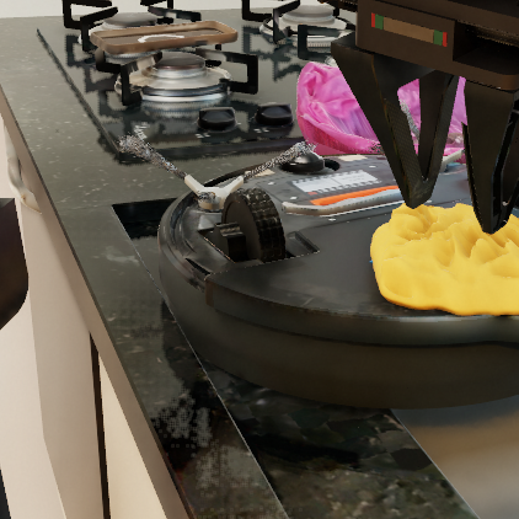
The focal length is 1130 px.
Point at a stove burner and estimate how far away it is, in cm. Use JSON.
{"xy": [180, 63], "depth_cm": 125.1}
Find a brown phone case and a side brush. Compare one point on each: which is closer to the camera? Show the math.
Brown phone case: pixel (172, 38), depth ≈ 124.0 cm
Side brush: pixel (218, 193), depth ≈ 82.9 cm
Depths: 82.9 < 124.0
Answer: side brush
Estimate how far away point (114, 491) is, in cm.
111.0
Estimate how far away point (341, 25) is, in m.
1.567
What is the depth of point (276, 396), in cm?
71.3
